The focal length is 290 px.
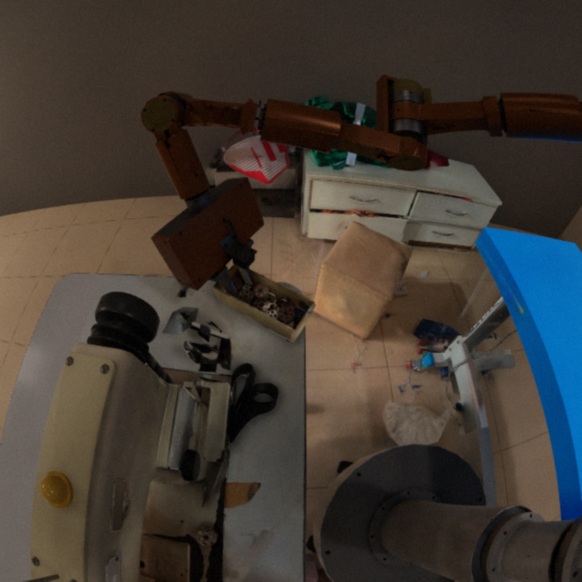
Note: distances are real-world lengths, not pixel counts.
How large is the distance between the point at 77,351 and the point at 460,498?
0.992 m

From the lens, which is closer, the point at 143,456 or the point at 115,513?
the point at 115,513

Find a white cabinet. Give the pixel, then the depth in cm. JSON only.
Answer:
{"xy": [467, 216], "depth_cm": 144.6}

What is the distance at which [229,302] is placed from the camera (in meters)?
0.452

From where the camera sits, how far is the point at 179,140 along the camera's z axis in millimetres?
282

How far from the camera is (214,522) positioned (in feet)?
0.893

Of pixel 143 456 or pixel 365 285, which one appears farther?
pixel 365 285

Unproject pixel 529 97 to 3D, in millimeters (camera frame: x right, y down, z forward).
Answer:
(300, -243, 210)

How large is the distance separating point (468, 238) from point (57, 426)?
1976 mm

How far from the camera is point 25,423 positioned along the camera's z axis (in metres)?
0.303

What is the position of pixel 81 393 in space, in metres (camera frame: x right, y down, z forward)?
(-0.155, 0.075, 0.162)

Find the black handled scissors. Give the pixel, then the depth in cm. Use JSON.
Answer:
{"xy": [246, 401], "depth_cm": 36.9}

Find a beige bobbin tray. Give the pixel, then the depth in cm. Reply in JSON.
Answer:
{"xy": [275, 286], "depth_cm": 46.0}

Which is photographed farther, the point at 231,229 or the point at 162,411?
the point at 231,229

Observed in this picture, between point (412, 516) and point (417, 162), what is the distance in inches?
28.61

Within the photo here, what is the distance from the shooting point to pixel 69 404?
0.156m

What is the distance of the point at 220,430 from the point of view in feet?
1.005

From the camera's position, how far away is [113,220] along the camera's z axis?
1.756 m

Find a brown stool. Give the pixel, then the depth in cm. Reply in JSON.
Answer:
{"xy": [376, 256], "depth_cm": 107.6}

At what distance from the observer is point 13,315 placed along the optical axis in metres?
1.239

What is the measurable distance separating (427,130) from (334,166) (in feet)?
3.473

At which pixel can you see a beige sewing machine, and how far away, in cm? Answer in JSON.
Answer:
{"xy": [111, 446], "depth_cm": 15.5}
